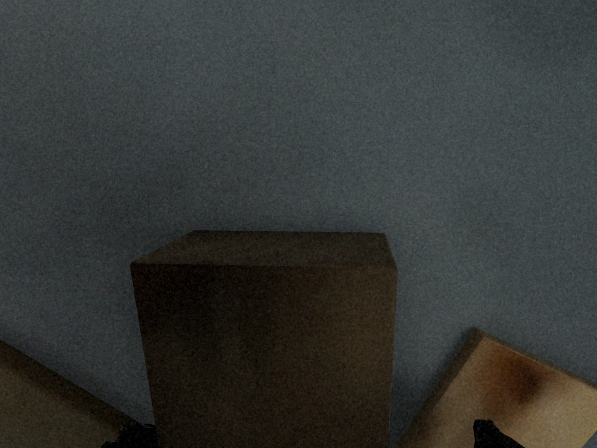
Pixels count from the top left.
(1) To aim straight at pixel <551, 371>, how far up or down in the gripper frame should the gripper travel? Reply in plain English.
Solution: In the wrist view, the vertical jog that puts the tool tip in line with pixel <551, 371> is 0.4 inches up.
(2) How much space is there between your fingertips and pixel <25, 428>? Reply in plain English.
Solution: From the end effector fingertips to pixel <25, 428> it is 3.3 inches.
(3) Where is pixel <551, 371> left-right relative to the gripper fingers, and how far? Reply in plain English.
Solution: The arm's lateral step to align the jaws with pixel <551, 371> is 2.5 inches right.
(4) if the hand moves 1 inch straight ahead, does it still fall short of pixel <551, 371>
True or false?
Solution: False.
